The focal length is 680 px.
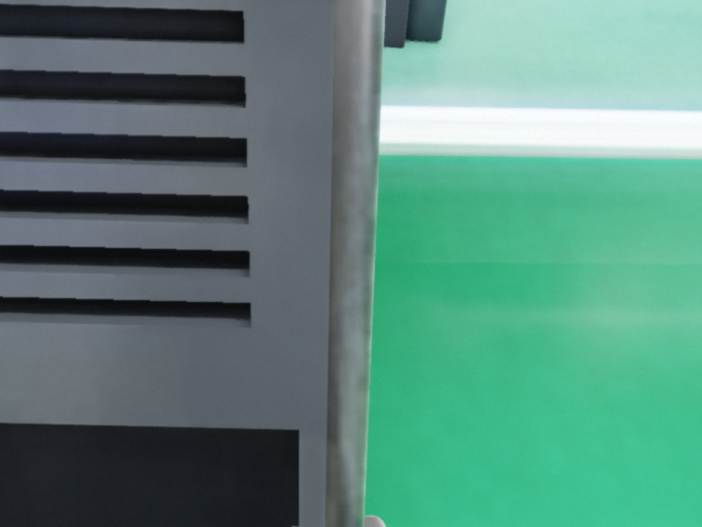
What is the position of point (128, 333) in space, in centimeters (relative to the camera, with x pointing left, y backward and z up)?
(2.4, -7.3, -0.7)

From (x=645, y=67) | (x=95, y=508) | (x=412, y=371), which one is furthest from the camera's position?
(x=645, y=67)

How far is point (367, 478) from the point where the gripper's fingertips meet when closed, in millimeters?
187

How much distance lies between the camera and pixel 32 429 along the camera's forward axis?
19.5 centimetres

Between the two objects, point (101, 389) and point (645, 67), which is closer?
point (101, 389)

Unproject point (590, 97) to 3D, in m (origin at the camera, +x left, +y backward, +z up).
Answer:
(-0.181, -0.516, 0.125)

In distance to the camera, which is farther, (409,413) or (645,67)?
(645,67)

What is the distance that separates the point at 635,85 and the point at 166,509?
47.7 centimetres

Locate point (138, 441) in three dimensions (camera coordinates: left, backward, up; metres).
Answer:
(0.061, -0.196, -0.051)

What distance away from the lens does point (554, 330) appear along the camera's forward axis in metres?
0.353

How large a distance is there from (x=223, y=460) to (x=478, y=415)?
15.1cm

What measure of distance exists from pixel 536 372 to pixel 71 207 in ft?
0.960

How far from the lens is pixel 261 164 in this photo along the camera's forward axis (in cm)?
6.7

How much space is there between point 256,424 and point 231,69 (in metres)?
0.039

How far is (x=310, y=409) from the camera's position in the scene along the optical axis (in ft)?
0.250

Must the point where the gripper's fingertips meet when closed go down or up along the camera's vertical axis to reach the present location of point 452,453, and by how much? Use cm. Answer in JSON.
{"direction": "down", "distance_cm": 3.7}

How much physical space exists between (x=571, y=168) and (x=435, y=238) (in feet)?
0.393

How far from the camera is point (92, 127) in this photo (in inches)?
2.58

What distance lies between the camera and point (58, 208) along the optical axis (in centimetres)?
7.2

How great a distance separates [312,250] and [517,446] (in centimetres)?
26.1

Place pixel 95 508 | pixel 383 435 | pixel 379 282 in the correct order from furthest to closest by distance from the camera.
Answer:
pixel 379 282 → pixel 383 435 → pixel 95 508

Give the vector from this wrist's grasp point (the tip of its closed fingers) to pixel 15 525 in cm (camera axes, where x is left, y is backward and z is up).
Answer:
(9.8, -9.7, -3.3)

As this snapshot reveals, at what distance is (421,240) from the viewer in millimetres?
397

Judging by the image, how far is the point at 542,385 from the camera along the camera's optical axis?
0.328 metres

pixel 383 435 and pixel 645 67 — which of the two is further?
pixel 645 67

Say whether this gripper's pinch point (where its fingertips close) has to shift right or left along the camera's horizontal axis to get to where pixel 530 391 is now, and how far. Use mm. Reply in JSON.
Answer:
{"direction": "right", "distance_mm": 89}

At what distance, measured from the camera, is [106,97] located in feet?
0.228
